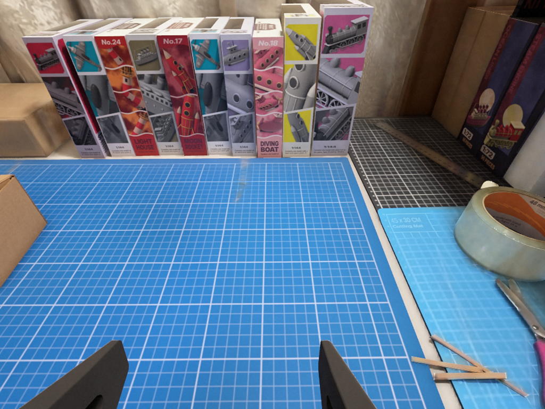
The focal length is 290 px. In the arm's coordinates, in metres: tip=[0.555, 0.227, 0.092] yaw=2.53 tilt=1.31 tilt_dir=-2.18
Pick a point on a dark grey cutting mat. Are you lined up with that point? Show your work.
Dark grey cutting mat: pixel (415, 182)
Where the gripper would land if lowered vertically: below the image
Offset right in the image ≈ 0.226 m
Offset up in the image ≈ 0.299 m
Image right, in the arm's axes = (cos(yaw), sin(yaw)) = (cos(2.53), sin(2.53)) = (-0.819, 0.574)
Image up, in the arm's axes = (-sin(yaw), cos(yaw)) = (-0.574, -0.819)
Move = offset right × image right + offset up × image up = 0.226 × (-0.819, 0.574) + 0.299 × (-0.574, -0.819) = (-0.357, -0.115) m
Target = tip + move = (0.555, 0.227) + (-0.357, -0.115) = (0.198, 0.112) m
Distance to move = √((-0.357)² + (-0.115)²) = 0.375 m
Lined up (within 0.02 m)? 0.375 ≥ 0.02, so no
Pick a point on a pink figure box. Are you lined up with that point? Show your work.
Pink figure box: pixel (266, 135)
Where the gripper would land if lowered vertically: below the image
Offset right in the image ≈ 0.007 m
Offset up in the image ≈ 0.378 m
Image right, in the arm's axes = (cos(yaw), sin(yaw)) = (cos(2.53), sin(2.53)) = (-0.819, 0.574)
Image up, in the arm's axes = (-sin(yaw), cos(yaw)) = (-0.574, -0.819)
Move = offset right × image right + offset up × image up = 0.007 × (-0.819, 0.574) + 0.378 × (-0.574, -0.819) = (-0.223, -0.306) m
Target = tip + move = (0.555, 0.227) + (-0.223, -0.306) = (0.332, -0.079) m
Distance to move = √((-0.223)² + (-0.306)²) = 0.379 m
Lined up (within 0.02 m)? 0.379 ≥ 0.02, so no
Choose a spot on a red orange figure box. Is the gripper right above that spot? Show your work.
Red orange figure box: pixel (136, 108)
Where the gripper would land if lowered vertically: below the image
Offset right in the image ≈ -0.189 m
Offset up in the image ≈ 0.386 m
Image right, in the arm's axes = (cos(yaw), sin(yaw)) = (cos(2.53), sin(2.53)) = (-0.819, 0.574)
Image up, in the arm's axes = (-sin(yaw), cos(yaw)) = (-0.574, -0.819)
Move = offset right × image right + offset up × image up = -0.189 × (-0.819, 0.574) + 0.386 × (-0.574, -0.819) = (-0.067, -0.425) m
Target = tip + move = (0.555, 0.227) + (-0.067, -0.425) = (0.488, -0.198) m
Distance to move = √((-0.067)² + (-0.425)²) = 0.430 m
Lined up (within 0.02 m)? 0.430 ≥ 0.02, so no
